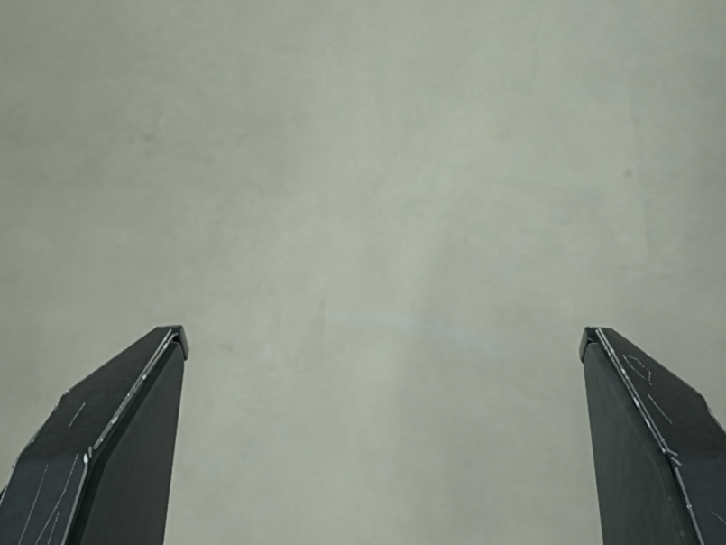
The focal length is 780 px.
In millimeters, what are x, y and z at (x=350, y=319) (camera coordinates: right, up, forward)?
(-3, -12, 198)

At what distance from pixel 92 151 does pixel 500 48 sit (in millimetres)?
112

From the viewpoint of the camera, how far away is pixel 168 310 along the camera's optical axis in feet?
0.66

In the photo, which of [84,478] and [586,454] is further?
[586,454]

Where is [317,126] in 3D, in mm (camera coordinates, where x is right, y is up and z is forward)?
(-12, 39, 208)

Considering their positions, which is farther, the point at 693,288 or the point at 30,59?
the point at 30,59

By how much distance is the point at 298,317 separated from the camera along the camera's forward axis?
0.20 m

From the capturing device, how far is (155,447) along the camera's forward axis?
0.311 ft

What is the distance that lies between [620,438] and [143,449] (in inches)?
2.15

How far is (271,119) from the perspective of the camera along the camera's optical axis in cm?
21.0

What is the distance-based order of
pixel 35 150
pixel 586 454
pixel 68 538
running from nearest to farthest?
pixel 68 538, pixel 586 454, pixel 35 150

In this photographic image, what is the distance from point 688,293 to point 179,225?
131 millimetres

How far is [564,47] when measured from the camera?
20.8 centimetres

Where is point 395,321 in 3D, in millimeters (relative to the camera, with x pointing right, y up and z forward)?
(8, -12, 197)

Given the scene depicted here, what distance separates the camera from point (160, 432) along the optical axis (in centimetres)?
9.6

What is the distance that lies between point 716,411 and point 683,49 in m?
0.09

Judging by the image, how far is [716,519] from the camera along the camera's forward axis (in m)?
0.07

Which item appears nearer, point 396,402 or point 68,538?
point 68,538

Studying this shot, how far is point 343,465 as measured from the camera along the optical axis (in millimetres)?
192

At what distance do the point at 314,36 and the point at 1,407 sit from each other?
12.6 centimetres

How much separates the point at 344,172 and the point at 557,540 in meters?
0.10

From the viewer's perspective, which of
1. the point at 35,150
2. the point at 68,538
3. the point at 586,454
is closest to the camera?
the point at 68,538

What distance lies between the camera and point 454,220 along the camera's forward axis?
0.20 m
